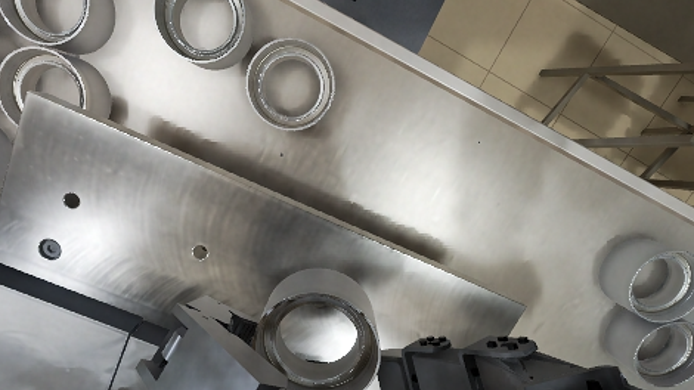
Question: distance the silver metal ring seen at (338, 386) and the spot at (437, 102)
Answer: approx. 23.7 cm

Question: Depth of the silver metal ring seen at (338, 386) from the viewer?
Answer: approx. 18.6 cm

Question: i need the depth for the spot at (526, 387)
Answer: approx. 10.9 cm

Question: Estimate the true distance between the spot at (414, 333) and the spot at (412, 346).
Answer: approx. 7.2 cm

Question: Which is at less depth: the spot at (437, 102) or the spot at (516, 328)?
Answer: the spot at (437, 102)

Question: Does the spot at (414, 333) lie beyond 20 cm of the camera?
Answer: yes

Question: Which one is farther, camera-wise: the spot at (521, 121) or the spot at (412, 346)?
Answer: the spot at (521, 121)

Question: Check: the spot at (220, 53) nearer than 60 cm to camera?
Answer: yes

